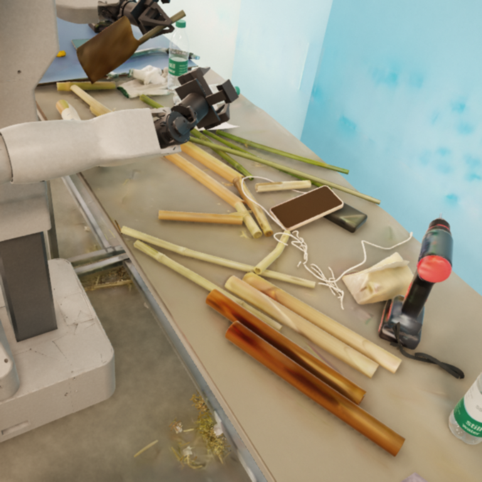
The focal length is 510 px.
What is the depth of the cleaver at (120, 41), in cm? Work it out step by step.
Real size ~ 9.9 cm
Edge pixels: (109, 25), (131, 56)
Size in the image = sqrt((131 - 109)**2 + (56 - 25)**2) = 38 px
Distance from the camera = focal length * real size / size in the image = 510 * 9.9 / 38 = 132.9 cm
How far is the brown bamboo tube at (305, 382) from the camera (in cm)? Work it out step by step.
Real size ~ 33.6 cm
Edge pixels: (228, 328), (400, 448)
Size in the image = sqrt((400 - 228)**2 + (448 - 328)**2) = 210 px
Distance from the camera = focal length * real size / size in the image = 510 * 33.6 / 210 = 81.6 cm
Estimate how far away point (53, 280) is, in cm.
174.7
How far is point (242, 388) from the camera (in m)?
0.864
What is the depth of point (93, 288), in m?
2.058
